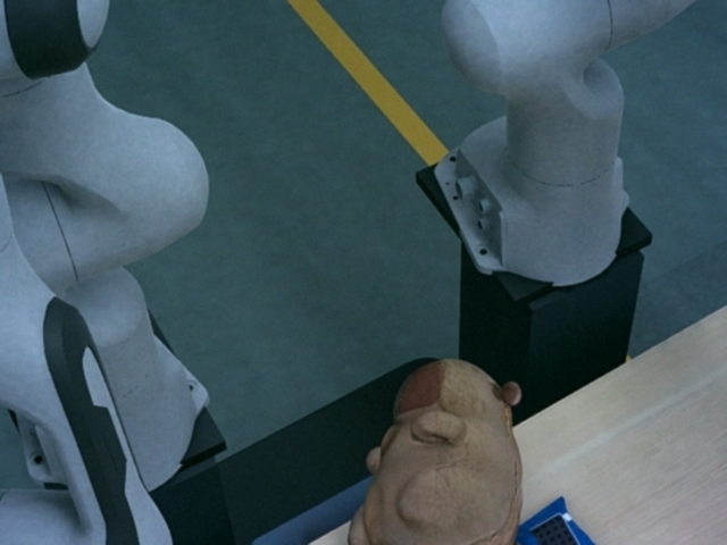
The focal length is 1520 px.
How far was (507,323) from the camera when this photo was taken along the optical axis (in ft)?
5.39

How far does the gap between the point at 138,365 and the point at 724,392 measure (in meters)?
0.58

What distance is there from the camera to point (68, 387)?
0.93 meters

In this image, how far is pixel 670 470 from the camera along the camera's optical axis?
1.44m

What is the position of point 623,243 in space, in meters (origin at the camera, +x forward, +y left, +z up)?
(1.590, -0.272, 0.030)

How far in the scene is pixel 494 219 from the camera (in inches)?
61.39

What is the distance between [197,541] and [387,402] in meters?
0.76

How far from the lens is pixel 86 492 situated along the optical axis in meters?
0.97

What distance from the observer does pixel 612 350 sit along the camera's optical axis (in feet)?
5.64

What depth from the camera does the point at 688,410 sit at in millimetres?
1480

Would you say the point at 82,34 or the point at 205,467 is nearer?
the point at 82,34

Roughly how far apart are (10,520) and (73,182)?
25.3cm

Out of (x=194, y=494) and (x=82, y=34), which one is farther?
(x=194, y=494)

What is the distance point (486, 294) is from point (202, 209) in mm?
524

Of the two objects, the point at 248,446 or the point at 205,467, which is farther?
the point at 248,446

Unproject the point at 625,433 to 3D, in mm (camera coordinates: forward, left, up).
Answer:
(1467, -253, -155)

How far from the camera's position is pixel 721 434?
57.56 inches
